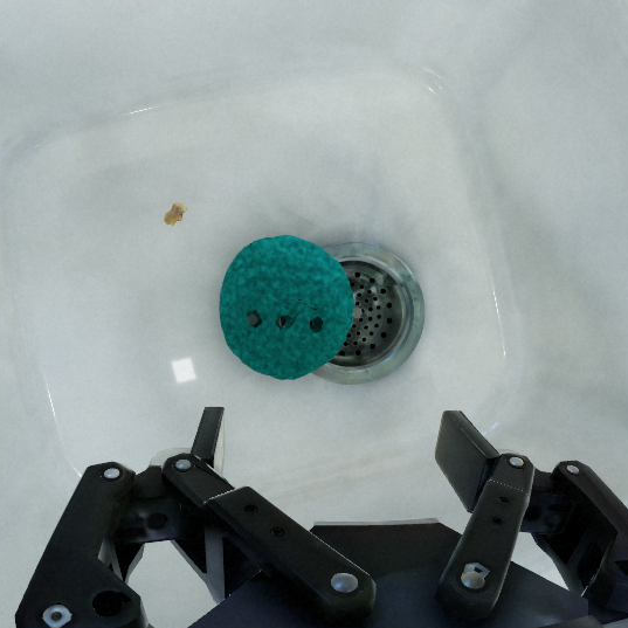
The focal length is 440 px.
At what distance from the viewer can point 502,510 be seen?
0.087 meters

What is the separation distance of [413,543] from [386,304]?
289mm

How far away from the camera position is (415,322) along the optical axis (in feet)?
1.148

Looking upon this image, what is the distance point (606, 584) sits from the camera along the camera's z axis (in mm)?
69

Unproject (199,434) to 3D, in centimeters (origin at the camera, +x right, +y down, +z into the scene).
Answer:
(-3.5, 3.7, 12.8)

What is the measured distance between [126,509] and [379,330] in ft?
0.957

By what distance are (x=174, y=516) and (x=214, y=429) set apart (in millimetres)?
35

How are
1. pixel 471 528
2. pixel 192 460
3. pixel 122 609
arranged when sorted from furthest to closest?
1. pixel 192 460
2. pixel 471 528
3. pixel 122 609

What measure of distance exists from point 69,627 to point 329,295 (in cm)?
25.4

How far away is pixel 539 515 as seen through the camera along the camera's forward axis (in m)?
0.111

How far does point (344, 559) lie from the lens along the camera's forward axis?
71 mm

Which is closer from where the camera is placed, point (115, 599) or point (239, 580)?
point (115, 599)

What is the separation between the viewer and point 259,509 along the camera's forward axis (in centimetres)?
8.4

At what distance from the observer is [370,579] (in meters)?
0.067

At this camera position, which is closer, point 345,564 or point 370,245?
point 345,564

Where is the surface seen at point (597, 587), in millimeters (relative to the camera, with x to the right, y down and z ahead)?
(66, 58, 71)

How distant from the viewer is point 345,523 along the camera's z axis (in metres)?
0.093
